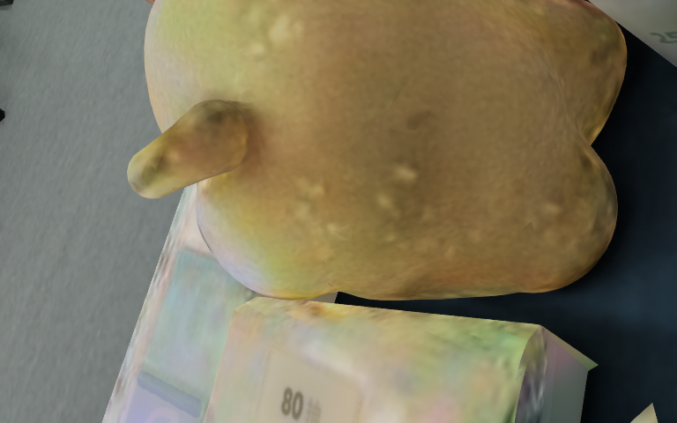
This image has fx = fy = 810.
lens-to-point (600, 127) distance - 25.7 centimeters
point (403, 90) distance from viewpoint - 21.6 centimeters
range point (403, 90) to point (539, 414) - 9.1 centimeters
